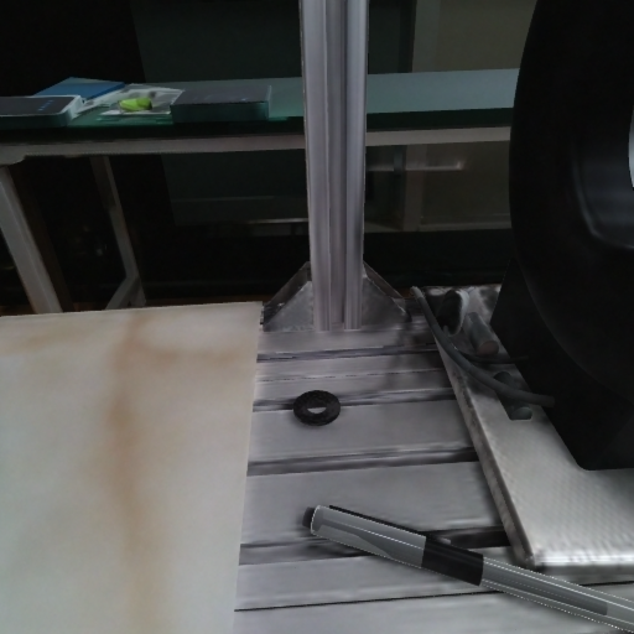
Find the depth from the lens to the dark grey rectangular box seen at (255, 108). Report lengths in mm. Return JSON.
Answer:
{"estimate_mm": 870}
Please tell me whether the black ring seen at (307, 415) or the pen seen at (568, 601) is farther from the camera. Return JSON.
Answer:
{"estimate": "black ring"}
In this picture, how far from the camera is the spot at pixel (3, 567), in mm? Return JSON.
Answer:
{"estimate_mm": 177}
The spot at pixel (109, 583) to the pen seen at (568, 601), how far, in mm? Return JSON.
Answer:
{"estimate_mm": 157}
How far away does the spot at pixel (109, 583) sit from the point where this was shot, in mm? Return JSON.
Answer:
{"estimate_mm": 171}
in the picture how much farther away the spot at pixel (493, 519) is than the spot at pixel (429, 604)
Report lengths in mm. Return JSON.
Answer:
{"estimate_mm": 26}
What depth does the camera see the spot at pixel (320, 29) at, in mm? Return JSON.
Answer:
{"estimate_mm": 210}
